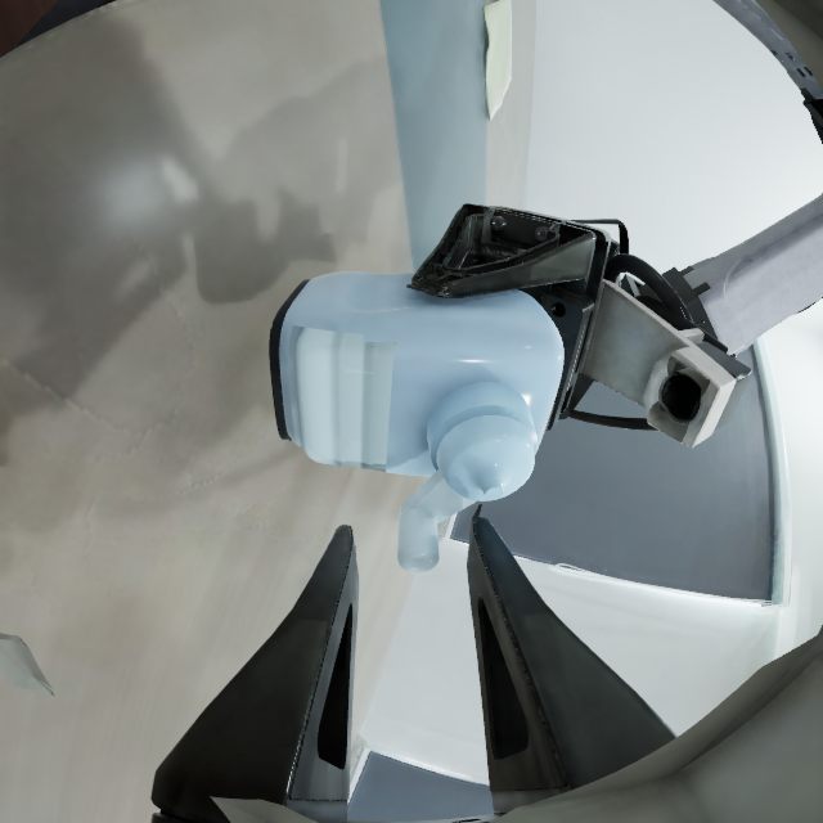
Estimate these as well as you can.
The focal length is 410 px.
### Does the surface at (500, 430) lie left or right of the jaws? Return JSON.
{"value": "right"}

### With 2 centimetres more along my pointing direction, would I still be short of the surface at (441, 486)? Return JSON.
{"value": false}

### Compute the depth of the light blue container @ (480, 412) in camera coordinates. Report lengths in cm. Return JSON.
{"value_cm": 9.9}

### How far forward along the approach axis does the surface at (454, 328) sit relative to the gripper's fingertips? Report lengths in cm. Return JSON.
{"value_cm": 3.5}

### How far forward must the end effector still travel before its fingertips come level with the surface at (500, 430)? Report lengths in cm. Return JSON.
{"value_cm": 0.9}

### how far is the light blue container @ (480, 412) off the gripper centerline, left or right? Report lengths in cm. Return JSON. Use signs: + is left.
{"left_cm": -1.7}

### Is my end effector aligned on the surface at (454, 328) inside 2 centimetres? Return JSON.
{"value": false}

